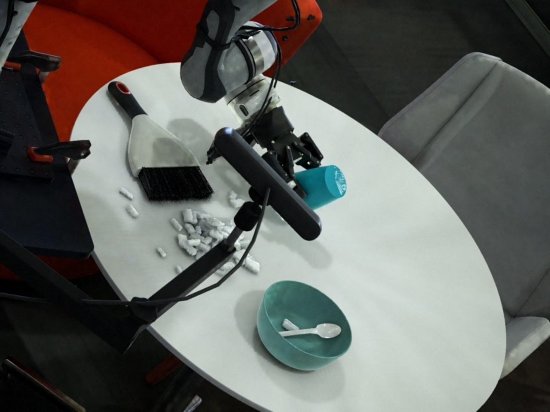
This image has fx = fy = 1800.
> Which is the closer of the two, the point at 127,140 or the point at 5,226?
point at 5,226
> How far from the camera would you say the small white utensil located at 326,333 is (metres)? Leave out the unit.
3.10
> How far off is the point at 90,172 from whoever took this picture (metres)? Leave out the unit.
3.15
